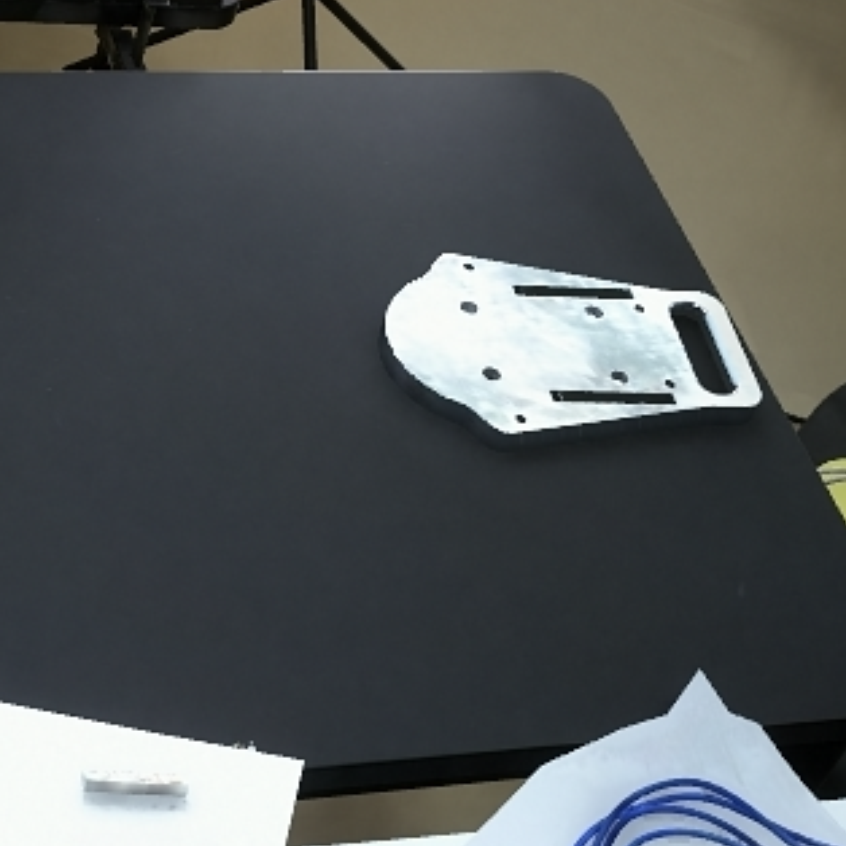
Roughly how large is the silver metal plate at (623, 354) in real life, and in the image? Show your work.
True size ≈ 29.3 cm
Edge pixels: (377, 337), (762, 397)
Apparent size = √((762 - 377)² + (397 - 337)²) = 390 px
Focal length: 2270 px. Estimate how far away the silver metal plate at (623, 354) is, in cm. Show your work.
Depth = focal length · true size / apparent size = 2270 · 29.3 / 390 = 170.5 cm
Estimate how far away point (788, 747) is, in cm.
157.3
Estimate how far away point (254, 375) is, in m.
1.635
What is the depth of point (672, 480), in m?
1.639
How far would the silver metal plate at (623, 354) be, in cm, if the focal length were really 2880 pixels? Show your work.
Depth = focal length · true size / apparent size = 2880 · 29.3 / 390 = 216.4 cm
